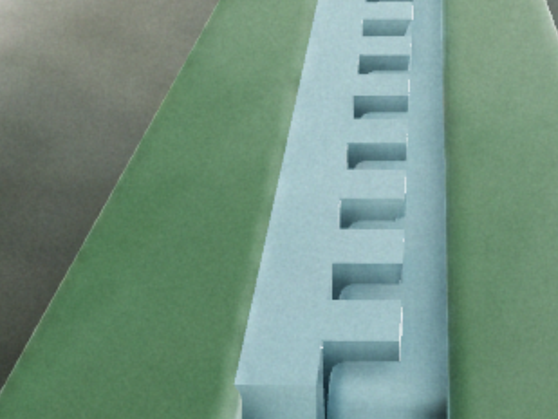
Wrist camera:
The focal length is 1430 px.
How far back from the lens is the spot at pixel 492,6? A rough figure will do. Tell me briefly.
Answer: 0.06 m, roughly.
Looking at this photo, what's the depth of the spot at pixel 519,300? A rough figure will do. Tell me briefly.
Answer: Somewhere near 0.04 m.
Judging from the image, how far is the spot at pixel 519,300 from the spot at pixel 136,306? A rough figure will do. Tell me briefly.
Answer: About 0.01 m apart.
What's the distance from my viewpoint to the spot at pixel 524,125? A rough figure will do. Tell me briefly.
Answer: Maybe 0.05 m.
